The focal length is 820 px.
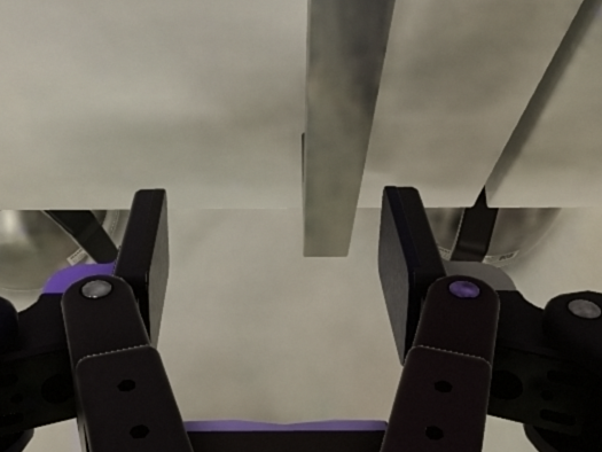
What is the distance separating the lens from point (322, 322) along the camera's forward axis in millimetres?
746

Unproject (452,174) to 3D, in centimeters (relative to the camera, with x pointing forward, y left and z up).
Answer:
(25.0, -4.5, 1.6)

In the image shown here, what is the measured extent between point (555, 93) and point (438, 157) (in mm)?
43

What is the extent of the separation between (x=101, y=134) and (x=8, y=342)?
102 mm

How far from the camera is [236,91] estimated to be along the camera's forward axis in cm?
20.0

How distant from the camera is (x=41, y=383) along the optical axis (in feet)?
0.44

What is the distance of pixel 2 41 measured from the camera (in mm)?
177

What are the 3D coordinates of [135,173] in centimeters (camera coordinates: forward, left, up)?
(24.6, 5.0, 1.6)

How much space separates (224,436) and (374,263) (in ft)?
2.16

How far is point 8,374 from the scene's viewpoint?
13.0 centimetres

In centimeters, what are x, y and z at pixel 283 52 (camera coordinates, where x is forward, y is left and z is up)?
(18.4, 0.4, 3.9)

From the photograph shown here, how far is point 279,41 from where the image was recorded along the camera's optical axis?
0.589 feet

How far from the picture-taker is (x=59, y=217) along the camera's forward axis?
1.992ft

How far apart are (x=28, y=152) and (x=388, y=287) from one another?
11.7cm

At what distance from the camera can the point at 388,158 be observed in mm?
238

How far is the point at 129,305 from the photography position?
0.435 feet
